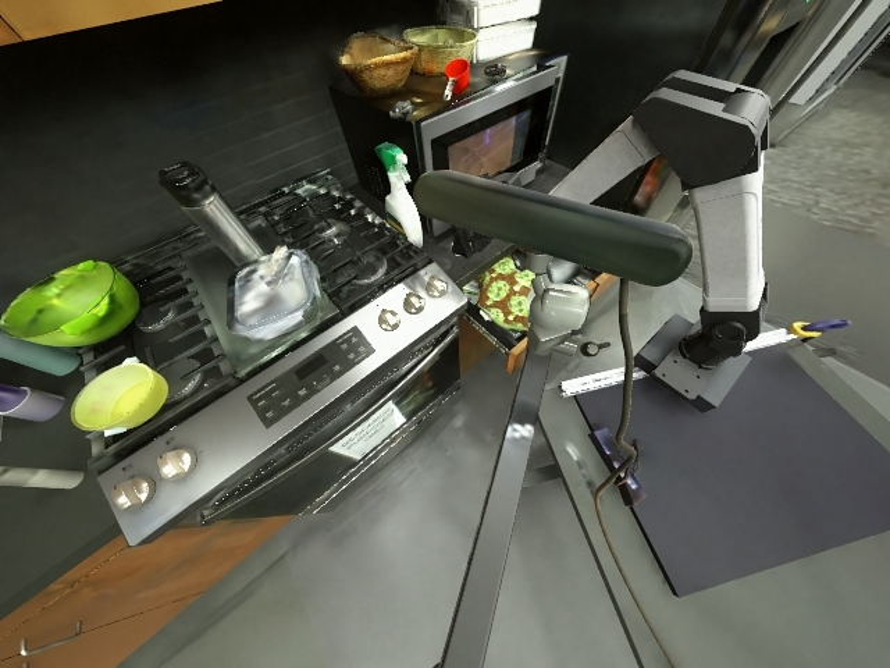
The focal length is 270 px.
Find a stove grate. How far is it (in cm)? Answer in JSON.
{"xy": [103, 450], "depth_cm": 48.4}
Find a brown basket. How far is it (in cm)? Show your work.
Position in the image: (383, 59)
Edges: (339, 54), (407, 76)
Size in the image = sqrt((407 - 339)**2 + (76 - 54)**2) = 71 px
Real size ~ 16.9 cm
Distance = focal length * real size / size in the image = 270 * 16.9 / 71 = 64.3 cm
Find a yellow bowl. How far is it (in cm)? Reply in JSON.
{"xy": [118, 397], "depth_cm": 51.8}
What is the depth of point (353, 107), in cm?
72.9
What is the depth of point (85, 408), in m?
0.476
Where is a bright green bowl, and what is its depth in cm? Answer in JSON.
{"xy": [77, 295], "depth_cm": 62.4}
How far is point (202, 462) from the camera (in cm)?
49.3
